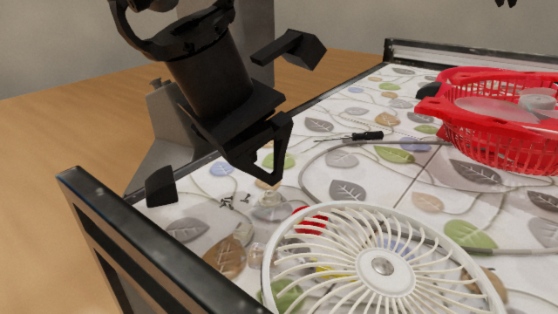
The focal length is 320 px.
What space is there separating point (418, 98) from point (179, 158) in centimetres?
67.9

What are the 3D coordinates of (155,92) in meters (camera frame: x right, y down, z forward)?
(-0.358, -0.189, 0.918)

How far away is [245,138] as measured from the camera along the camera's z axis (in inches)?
10.44

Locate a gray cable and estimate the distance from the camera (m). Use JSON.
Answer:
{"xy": [412, 142], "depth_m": 0.487}

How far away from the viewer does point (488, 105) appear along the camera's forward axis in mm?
422

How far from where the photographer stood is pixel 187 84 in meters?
0.242

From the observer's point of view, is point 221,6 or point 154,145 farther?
point 154,145

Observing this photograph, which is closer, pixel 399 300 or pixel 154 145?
pixel 399 300

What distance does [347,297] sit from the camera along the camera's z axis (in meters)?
0.228

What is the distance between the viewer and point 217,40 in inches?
9.09

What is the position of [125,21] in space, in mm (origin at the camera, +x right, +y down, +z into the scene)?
(-98, -87, 202)

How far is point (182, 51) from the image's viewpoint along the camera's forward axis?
0.219 m

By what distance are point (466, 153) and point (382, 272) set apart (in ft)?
0.829

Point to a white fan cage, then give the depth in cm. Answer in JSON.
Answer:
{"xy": [371, 263], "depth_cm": 25.2}

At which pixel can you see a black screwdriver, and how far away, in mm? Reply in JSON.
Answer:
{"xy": [355, 135], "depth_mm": 495}

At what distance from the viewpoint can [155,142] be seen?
1.016m

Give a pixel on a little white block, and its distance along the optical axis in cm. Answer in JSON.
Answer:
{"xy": [242, 228], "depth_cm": 32.7}

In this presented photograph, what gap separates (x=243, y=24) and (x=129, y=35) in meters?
0.513

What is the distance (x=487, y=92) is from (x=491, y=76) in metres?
0.167

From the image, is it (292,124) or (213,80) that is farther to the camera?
(292,124)

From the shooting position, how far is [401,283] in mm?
239
